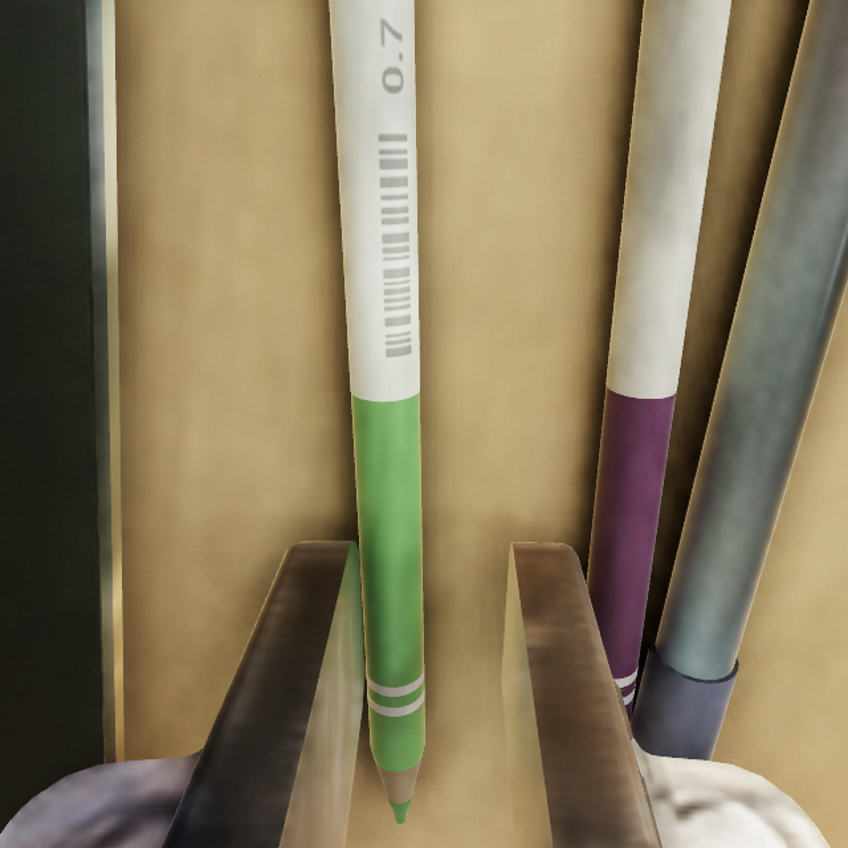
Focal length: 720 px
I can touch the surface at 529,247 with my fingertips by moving 0.01 metres to the right, 0.04 metres up and 0.01 metres forward.
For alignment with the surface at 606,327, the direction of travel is right.
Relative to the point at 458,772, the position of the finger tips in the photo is higher.
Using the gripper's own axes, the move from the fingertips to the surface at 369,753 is 0.01 metres to the left, 0.03 metres down and 0.01 metres forward.
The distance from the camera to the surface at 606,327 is 0.07 metres.
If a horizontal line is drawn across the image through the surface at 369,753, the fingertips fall above it.
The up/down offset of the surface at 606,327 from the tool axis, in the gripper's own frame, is 0.03 metres up.
